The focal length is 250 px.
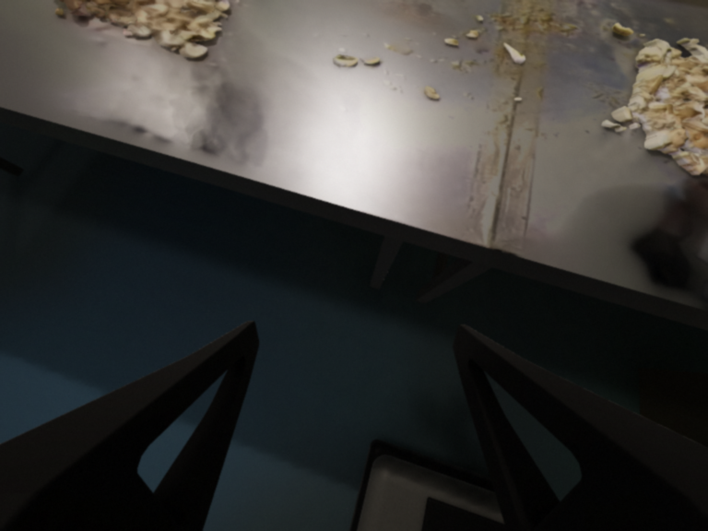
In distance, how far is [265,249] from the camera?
3.313ft

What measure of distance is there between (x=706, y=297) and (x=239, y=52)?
56.8 cm

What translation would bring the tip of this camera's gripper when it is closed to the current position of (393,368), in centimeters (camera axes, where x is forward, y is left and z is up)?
(76.8, -13.6, -33.1)

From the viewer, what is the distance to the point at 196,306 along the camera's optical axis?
942mm

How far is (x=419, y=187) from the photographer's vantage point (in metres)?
0.264

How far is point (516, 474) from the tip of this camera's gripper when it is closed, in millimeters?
71

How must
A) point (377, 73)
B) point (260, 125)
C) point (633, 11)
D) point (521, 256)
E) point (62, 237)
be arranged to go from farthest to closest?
1. point (62, 237)
2. point (633, 11)
3. point (377, 73)
4. point (260, 125)
5. point (521, 256)

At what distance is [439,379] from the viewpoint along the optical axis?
2.861 ft

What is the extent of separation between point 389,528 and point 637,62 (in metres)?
0.961

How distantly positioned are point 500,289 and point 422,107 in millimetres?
871

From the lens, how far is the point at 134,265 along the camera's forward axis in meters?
0.988

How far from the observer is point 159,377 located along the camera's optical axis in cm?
6.5

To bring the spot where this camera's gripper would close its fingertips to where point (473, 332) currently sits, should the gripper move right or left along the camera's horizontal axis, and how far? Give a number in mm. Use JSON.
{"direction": "right", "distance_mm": 47}

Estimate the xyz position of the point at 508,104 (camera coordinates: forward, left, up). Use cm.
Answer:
(29.8, -18.3, 19.1)

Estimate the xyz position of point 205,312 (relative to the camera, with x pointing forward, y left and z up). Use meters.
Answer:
(0.935, 0.555, -0.177)

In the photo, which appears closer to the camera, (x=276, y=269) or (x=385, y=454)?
(x=385, y=454)

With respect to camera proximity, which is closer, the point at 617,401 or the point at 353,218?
the point at 353,218

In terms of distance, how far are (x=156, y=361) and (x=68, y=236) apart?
0.668 m

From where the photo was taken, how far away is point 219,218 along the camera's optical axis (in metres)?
1.050

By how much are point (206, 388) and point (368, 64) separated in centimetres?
38.2

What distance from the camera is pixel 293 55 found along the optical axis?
1.050 feet

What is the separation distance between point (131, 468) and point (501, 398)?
41.64 inches

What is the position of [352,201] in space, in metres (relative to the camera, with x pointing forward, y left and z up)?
(0.259, 0.001, 0.066)

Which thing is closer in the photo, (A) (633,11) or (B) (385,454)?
(A) (633,11)

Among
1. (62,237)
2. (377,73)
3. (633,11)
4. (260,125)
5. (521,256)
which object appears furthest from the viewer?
(62,237)

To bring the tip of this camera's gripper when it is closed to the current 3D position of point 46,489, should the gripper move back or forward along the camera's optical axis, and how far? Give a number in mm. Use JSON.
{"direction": "back", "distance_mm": 76}

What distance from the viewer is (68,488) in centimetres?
4.0
